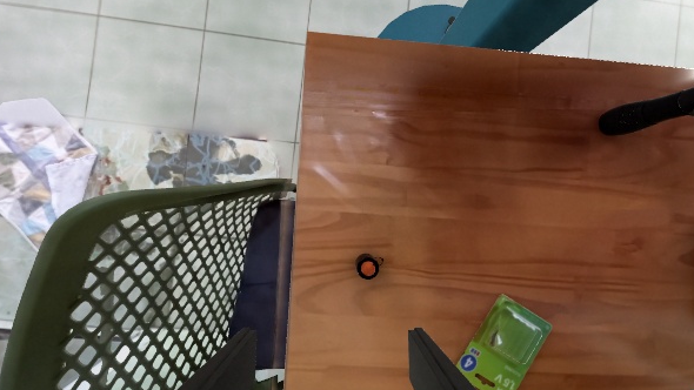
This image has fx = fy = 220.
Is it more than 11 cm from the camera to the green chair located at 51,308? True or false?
true
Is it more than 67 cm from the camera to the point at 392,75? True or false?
false
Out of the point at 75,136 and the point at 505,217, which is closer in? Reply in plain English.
The point at 505,217 is the nearer one.
